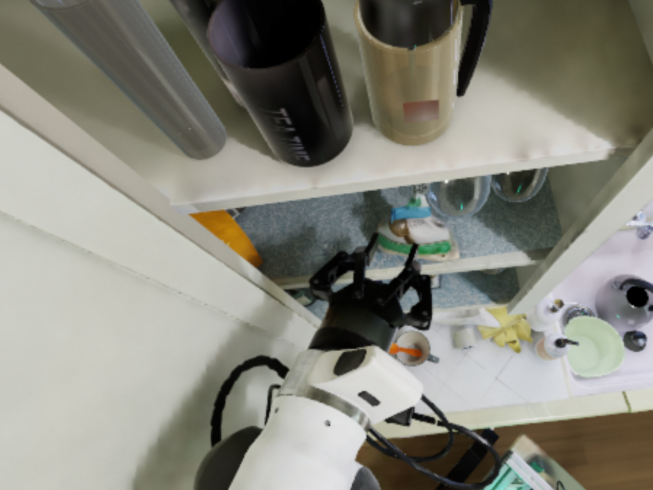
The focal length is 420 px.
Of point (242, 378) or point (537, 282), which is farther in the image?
point (537, 282)

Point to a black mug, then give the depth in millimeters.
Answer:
(301, 61), 277 millimeters

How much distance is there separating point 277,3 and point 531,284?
1.835ft

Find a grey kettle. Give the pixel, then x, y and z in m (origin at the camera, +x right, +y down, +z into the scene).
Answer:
[620,294], at (0.929, 0.157, 1.174)

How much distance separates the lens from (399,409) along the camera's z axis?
0.339 m

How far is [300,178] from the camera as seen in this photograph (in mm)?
376

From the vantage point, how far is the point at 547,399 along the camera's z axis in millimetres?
1066

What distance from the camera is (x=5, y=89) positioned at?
0.259m

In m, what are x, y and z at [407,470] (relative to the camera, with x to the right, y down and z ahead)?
(0.392, 1.076, 1.880)

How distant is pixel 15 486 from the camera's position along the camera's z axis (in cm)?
31.7

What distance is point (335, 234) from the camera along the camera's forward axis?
2.180 ft

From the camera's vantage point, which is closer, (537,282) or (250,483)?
(250,483)

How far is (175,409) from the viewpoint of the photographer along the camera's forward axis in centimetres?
45.9

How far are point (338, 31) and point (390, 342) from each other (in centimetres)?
30.8

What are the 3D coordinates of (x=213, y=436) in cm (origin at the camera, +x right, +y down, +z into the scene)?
(-12.5, 22.5, 50.3)

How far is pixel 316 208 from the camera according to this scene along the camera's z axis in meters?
0.688

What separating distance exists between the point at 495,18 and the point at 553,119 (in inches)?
4.89

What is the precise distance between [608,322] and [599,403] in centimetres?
31.9
